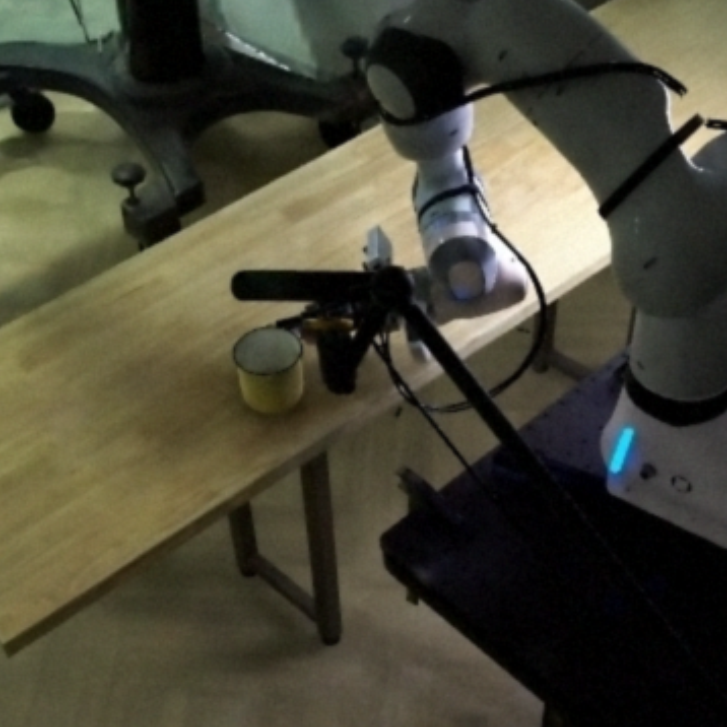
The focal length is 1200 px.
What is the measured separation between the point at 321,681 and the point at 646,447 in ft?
3.396

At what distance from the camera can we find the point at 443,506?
1377 millimetres

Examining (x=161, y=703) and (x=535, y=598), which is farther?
(x=161, y=703)

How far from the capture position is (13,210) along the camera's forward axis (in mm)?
3191

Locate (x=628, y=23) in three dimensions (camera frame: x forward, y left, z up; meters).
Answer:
(2.374, -0.507, 0.652)

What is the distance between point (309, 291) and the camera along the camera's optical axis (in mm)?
1166

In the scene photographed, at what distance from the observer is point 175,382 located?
172.9 centimetres

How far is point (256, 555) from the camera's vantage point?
227.8 centimetres

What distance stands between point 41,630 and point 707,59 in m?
1.579

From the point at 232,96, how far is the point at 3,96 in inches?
26.72

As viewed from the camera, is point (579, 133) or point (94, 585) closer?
point (579, 133)

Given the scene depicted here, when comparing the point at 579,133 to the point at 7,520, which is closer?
the point at 579,133

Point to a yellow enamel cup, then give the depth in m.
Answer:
(273, 364), 1.720 m

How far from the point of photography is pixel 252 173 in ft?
10.693

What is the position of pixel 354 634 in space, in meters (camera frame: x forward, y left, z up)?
(2.220, 0.017, -0.504)

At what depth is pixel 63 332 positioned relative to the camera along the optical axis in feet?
5.961

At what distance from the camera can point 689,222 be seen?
108.8 centimetres

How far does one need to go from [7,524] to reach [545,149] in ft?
3.640
